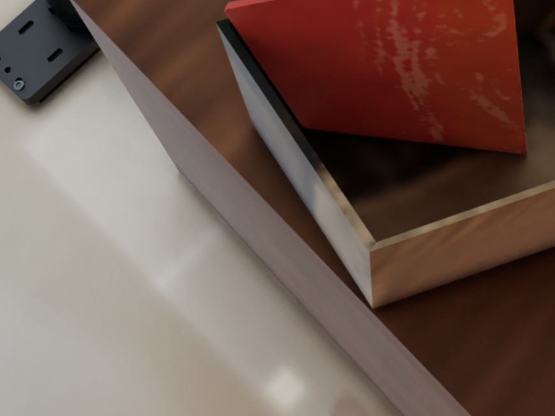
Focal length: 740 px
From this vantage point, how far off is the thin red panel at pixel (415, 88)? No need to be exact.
26 cm
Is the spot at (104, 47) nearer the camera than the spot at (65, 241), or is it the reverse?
the spot at (104, 47)
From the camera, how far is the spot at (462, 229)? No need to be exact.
22 cm
